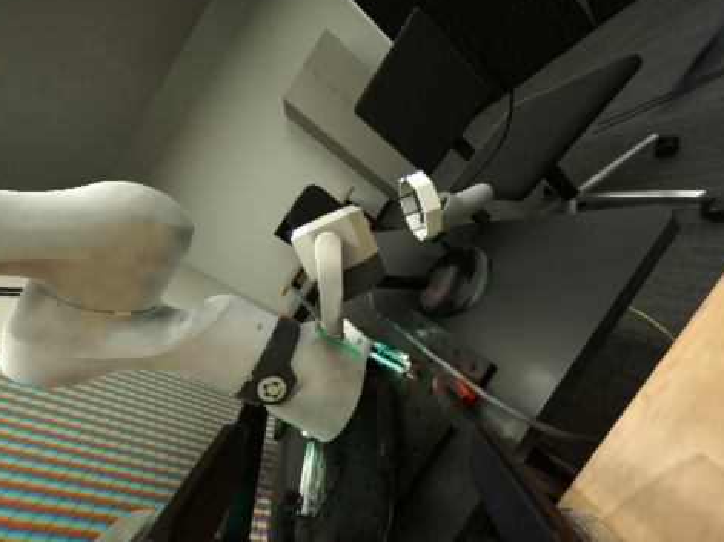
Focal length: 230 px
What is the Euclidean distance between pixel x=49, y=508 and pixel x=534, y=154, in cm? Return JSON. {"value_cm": 175.8}
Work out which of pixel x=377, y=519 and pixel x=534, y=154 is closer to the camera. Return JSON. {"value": "pixel x=377, y=519"}
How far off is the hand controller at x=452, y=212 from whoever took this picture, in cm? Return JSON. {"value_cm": 28.8}
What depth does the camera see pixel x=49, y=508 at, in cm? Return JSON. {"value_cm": 59.2}
